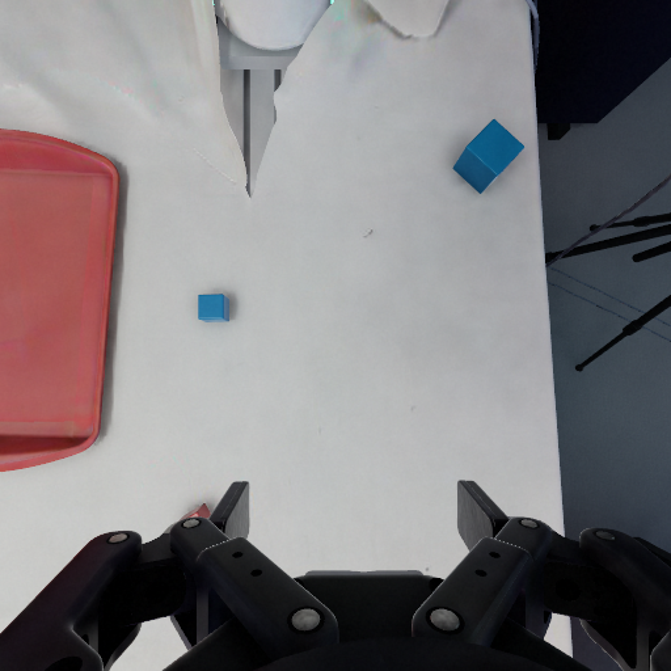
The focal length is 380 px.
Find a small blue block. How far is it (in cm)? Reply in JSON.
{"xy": [216, 304], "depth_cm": 43.6}
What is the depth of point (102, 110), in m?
0.48
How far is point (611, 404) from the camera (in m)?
1.23
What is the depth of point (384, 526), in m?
0.45
